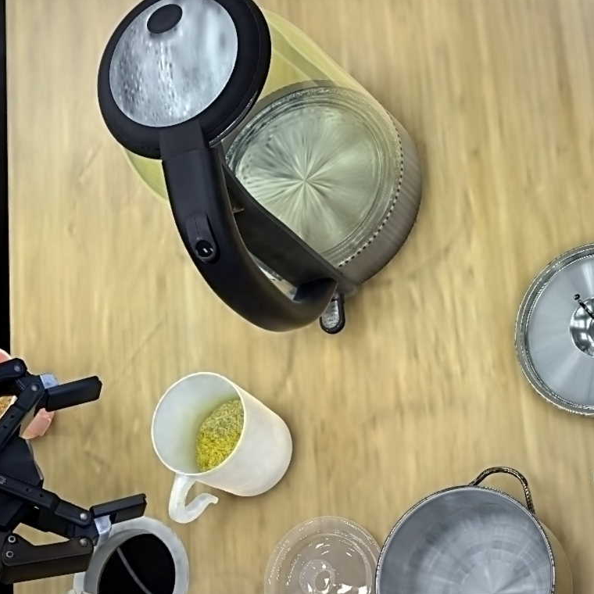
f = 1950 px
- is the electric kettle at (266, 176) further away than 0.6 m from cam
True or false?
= true
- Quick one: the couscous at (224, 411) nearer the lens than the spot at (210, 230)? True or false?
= false
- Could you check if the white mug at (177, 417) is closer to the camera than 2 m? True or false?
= true
